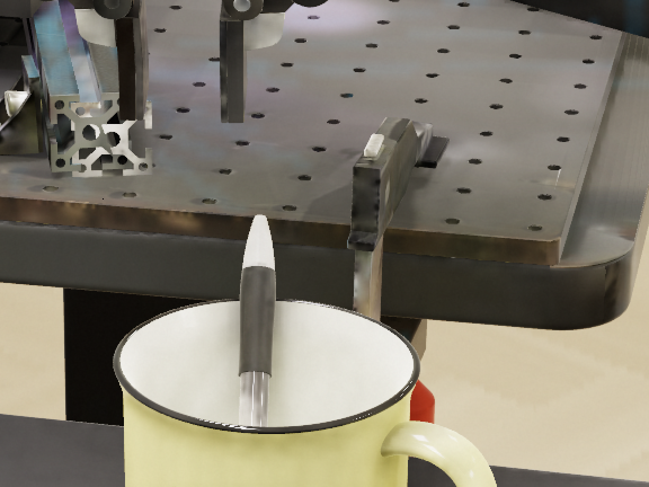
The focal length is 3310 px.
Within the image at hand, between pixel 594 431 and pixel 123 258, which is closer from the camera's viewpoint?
pixel 123 258

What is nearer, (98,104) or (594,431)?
(98,104)

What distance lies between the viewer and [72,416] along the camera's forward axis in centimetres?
202.5

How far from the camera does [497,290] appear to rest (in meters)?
1.190

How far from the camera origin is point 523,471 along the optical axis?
114.5 cm

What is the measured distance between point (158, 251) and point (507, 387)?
1.724 meters

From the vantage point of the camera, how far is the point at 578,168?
1.243m

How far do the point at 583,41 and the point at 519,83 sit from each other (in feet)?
0.195

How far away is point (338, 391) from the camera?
1064mm

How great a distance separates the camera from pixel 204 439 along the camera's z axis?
0.988 m

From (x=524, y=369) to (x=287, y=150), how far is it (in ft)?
5.608

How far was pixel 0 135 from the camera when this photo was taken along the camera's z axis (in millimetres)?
1235

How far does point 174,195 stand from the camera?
1.213 meters

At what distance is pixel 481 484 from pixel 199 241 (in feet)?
0.783

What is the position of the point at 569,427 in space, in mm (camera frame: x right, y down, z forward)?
(210, 158, 2841)

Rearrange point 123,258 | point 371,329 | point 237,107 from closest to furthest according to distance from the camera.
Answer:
1. point 237,107
2. point 371,329
3. point 123,258

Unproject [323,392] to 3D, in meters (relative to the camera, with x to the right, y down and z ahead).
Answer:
(0.000, 0.048, 1.068)

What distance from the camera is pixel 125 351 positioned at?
1030mm

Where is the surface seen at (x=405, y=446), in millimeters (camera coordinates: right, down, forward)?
(24, 61, 999)

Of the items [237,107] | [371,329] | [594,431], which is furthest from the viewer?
[594,431]

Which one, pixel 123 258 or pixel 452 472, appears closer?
pixel 452 472

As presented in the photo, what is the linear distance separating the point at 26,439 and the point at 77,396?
857mm

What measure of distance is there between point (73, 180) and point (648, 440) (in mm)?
1649
